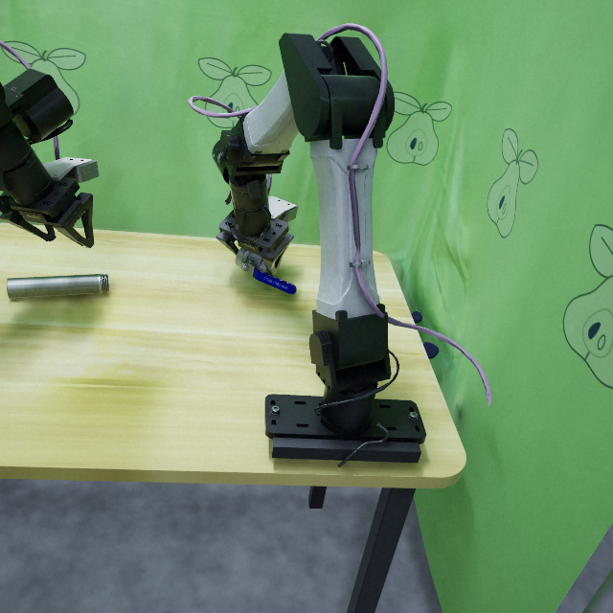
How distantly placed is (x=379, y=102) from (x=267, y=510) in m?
1.209

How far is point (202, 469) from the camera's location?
69.0 centimetres

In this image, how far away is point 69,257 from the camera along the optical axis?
1054 millimetres

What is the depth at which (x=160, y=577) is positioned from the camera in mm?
1347

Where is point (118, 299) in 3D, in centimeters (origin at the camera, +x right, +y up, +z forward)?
(-30.9, 1.2, 96.2)

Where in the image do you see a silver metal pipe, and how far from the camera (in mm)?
[97, 286], 950 mm

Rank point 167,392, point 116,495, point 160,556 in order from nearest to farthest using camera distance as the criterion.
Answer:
point 167,392
point 160,556
point 116,495

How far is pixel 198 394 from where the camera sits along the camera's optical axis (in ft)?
2.613

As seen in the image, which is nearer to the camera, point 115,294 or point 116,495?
point 115,294

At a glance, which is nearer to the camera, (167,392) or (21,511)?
(167,392)

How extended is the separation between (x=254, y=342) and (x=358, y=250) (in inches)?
12.71

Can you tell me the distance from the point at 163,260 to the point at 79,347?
11.22 inches

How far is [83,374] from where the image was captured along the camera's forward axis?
80.3 cm

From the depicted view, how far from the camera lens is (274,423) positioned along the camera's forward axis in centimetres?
71.6

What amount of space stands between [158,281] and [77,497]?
78.6 cm

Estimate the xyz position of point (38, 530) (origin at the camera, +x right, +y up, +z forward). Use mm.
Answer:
(-645, -539, 1409)

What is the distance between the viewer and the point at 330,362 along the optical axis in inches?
26.12

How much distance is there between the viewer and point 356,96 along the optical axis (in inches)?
23.74
